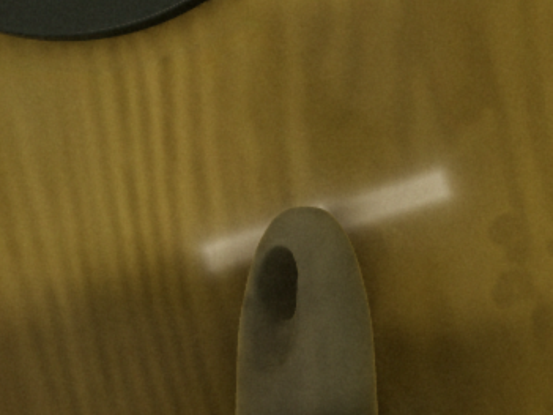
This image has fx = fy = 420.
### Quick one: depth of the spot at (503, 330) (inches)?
approximately 3.8 in

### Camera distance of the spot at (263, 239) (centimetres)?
approximately 7.6 cm

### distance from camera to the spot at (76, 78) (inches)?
approximately 4.9 in

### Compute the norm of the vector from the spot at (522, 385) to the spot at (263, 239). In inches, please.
approximately 3.2 in

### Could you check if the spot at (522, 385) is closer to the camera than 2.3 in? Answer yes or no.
no

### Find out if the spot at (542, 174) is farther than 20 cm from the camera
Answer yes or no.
no

